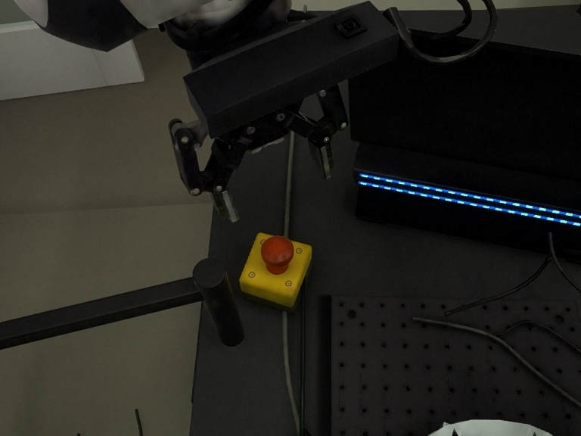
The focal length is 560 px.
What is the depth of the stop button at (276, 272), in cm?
69.3
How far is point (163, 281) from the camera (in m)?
1.611
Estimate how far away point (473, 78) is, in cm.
48.0
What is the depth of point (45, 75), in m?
1.895
